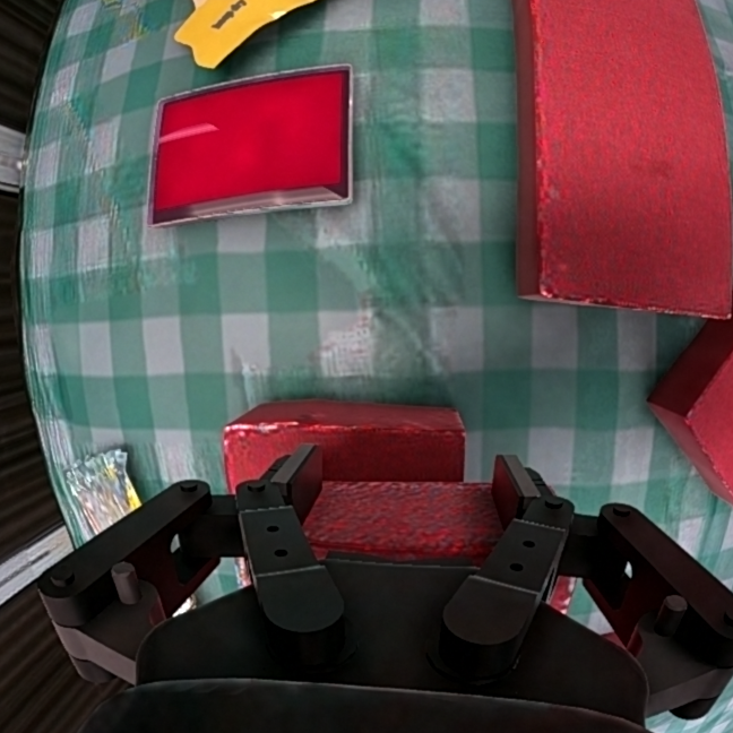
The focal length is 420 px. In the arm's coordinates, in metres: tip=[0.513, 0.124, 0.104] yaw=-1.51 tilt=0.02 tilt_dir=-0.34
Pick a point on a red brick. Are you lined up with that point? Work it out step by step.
Red brick: pixel (630, 188)
Where the gripper would land: (408, 443)
Error right in the image ~ 0.099 m
Error up in the image ~ 0.124 m
Image right, in the arm's axes = (cos(yaw), sin(yaw)) = (cos(-1.51), sin(-1.51)) = (0.061, -0.998)
Image up, in the arm's axes = (-sin(yaw), cos(yaw)) = (0.998, 0.061)
Move = error right * image right + error up * image up = 0.099 * (0.061, -0.998) + 0.124 * (0.998, 0.061) = (0.130, -0.091) m
Target = tip + move = (0.513, 0.124) + (0.130, -0.091) = (0.643, 0.033) m
Distance to move = sqrt(0.130**2 + (-0.091)**2) = 0.159 m
Lined up (within 0.02 m)? 0.159 >= 0.02, so no
